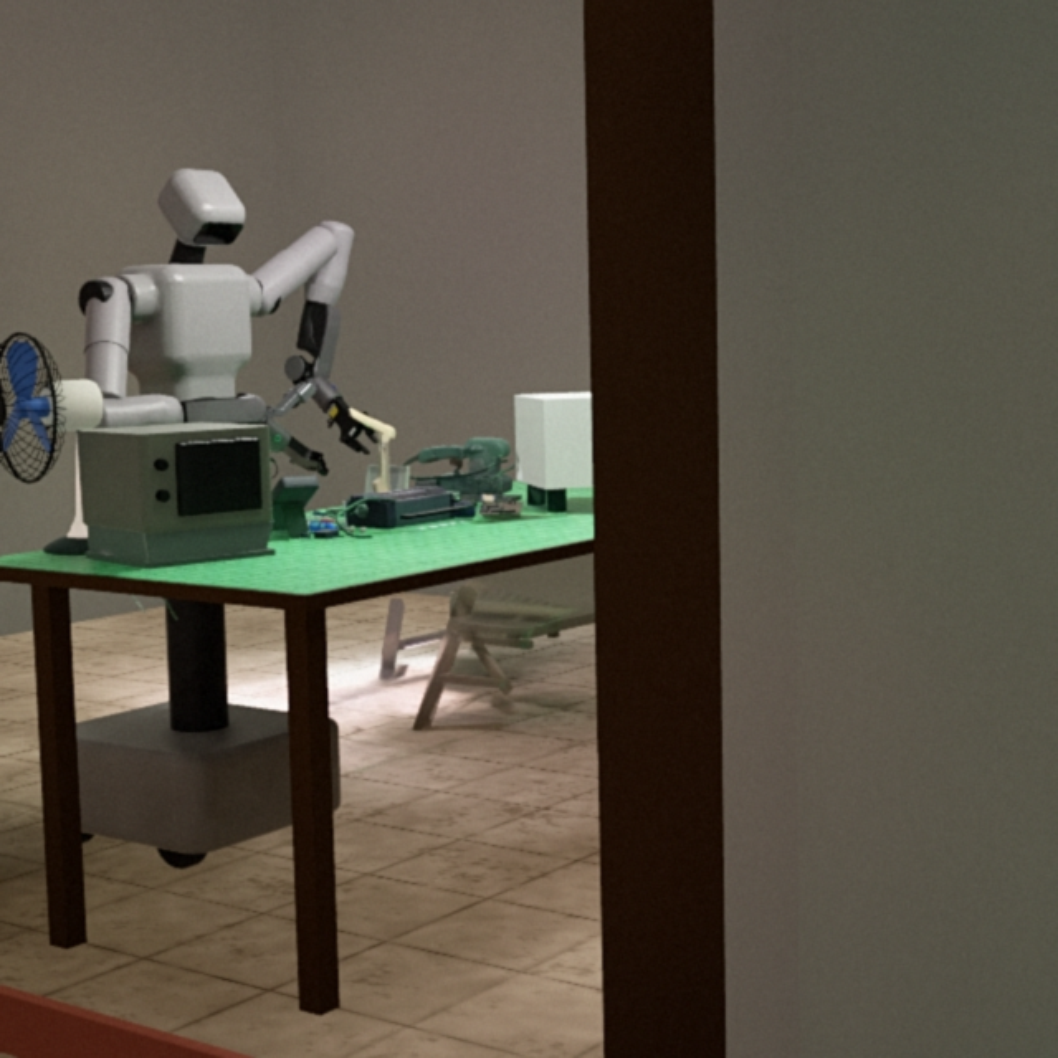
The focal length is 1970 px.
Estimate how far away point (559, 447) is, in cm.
419.8
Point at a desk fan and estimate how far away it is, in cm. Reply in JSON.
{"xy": [78, 395], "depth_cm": 371.4}
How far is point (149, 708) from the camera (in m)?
4.569
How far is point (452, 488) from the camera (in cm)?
454.9
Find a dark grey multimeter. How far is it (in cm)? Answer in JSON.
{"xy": [293, 513], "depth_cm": 392.4}
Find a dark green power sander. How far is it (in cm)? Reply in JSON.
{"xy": [495, 452], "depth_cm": 451.6}
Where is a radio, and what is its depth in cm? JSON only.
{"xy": [437, 503], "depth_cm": 414.9}
